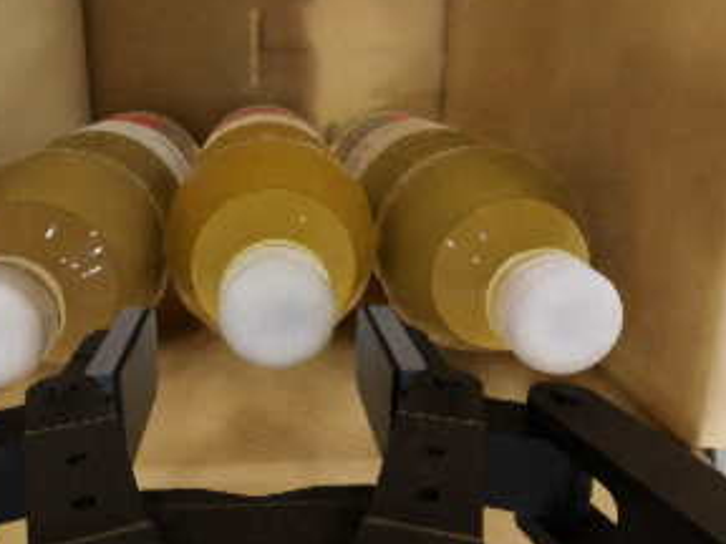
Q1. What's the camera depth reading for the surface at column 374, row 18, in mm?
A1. 403 millimeters.

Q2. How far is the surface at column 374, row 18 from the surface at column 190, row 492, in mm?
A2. 371 millimeters.

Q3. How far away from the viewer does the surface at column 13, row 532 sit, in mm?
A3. 151 millimeters.

